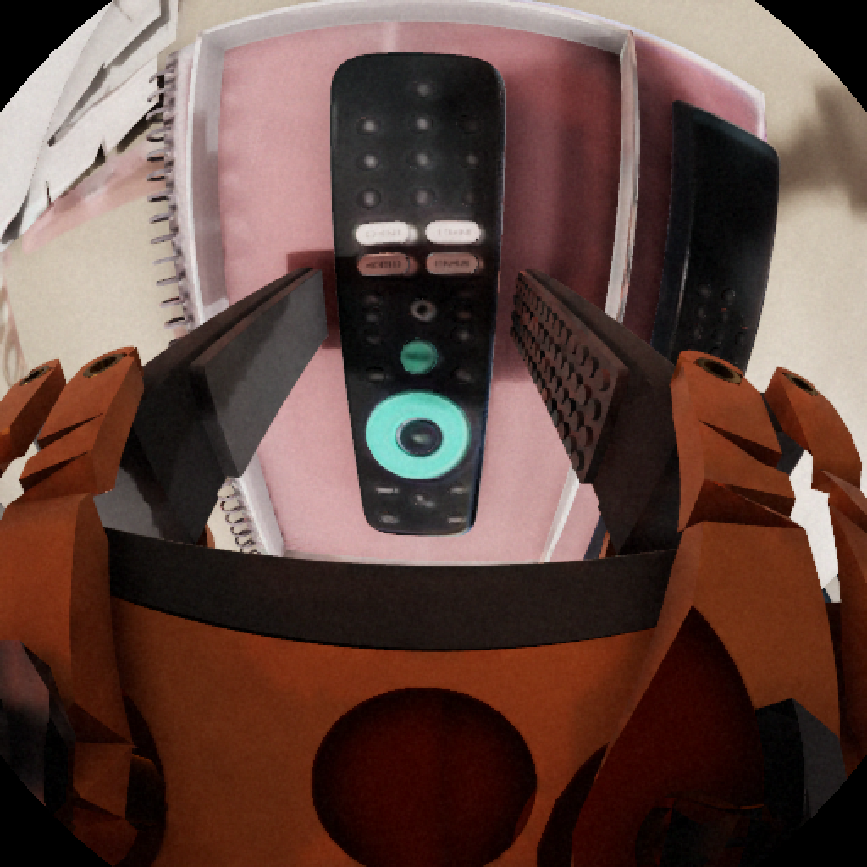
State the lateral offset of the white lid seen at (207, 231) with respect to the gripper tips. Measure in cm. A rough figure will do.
That's 7 cm left.

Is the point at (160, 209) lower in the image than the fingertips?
No.

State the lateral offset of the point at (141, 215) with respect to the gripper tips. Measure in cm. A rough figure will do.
That's 11 cm left.

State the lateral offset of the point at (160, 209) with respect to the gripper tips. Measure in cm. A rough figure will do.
That's 10 cm left.

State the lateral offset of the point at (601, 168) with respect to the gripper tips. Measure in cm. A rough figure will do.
That's 6 cm right.

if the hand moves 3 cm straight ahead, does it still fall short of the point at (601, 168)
no

